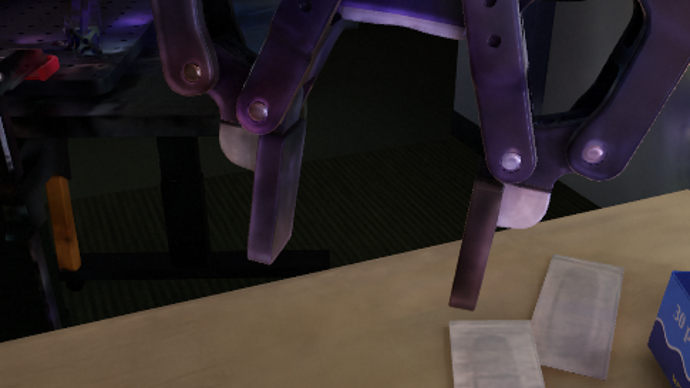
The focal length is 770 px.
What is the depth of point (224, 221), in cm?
202.8
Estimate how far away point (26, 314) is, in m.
0.767
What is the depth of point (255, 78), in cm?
19.1
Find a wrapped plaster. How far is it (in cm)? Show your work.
Position in the image: (561, 314)
Opposite edges: (535, 308), (614, 324)
Apparent size = sqrt((614 - 535)^2 + (324 - 308)^2) = 81 px
Real size ≈ 3.5 cm
Distance from the camera = focal length * real size / apparent size = 770 * 3.5 / 81 = 33.3 cm
